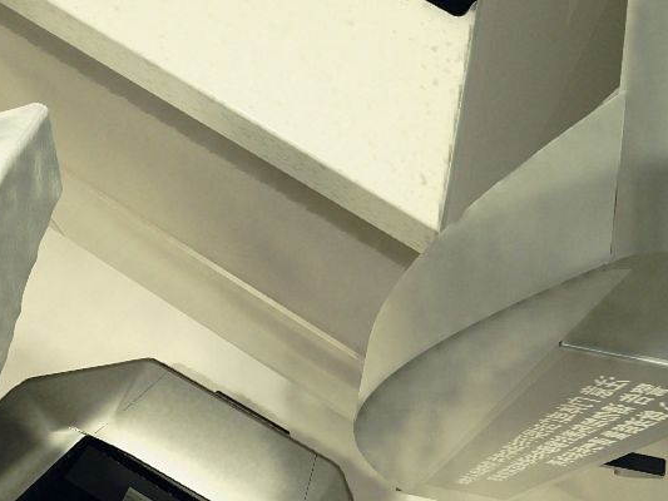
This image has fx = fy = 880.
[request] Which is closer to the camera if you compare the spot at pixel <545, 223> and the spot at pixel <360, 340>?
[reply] The spot at pixel <545, 223>.
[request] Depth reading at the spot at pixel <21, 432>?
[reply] 89.5 cm.
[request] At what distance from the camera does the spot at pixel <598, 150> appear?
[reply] 9.6 cm.
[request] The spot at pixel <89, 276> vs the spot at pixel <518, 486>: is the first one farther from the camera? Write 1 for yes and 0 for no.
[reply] 1
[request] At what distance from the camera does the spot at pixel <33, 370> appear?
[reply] 119.4 cm.
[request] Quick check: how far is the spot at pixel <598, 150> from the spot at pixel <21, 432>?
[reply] 89.2 cm.
